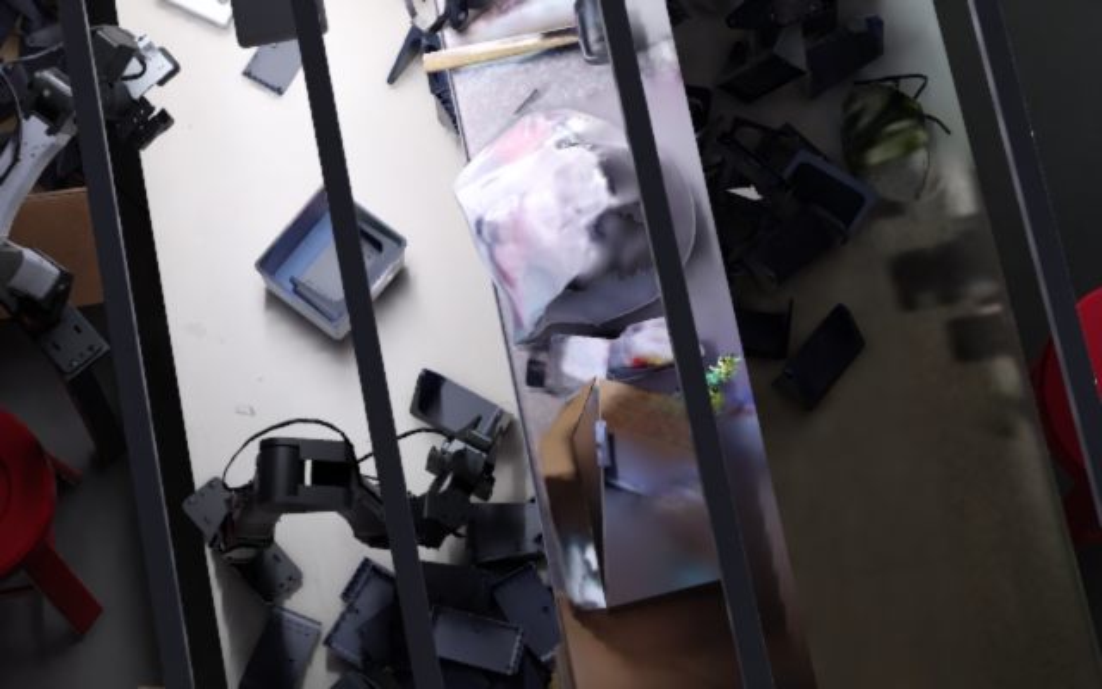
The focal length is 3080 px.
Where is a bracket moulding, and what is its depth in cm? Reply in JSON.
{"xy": [773, 252], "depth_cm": 457.1}
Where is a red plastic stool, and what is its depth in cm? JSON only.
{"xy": [28, 514], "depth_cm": 478.4}
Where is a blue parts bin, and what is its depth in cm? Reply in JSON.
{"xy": [302, 243], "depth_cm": 460.4}
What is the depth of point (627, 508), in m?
3.974
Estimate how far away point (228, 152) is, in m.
4.650
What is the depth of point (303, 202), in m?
4.626
